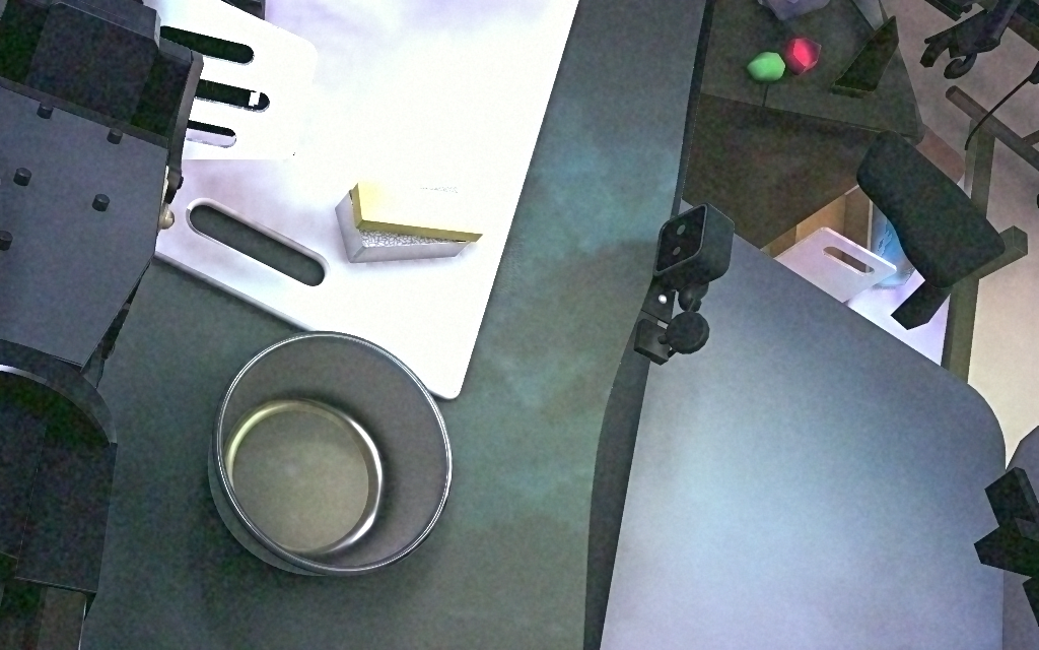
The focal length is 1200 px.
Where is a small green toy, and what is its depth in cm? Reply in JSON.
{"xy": [765, 69], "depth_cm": 121.4}
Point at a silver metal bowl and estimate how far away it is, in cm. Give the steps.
Position in the image: (325, 499)
Opposite edges: (208, 453), (452, 453)
Apparent size = 452 - 208 = 244 px
Actual size ≈ 12.2 cm
Depth = focal length × actual size / apparent size = 1200 × 12.2 / 244 = 60.0 cm
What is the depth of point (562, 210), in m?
0.774
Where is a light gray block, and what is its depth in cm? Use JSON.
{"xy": [354, 243], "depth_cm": 66.2}
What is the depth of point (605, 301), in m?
0.762
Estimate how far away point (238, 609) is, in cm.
57.2
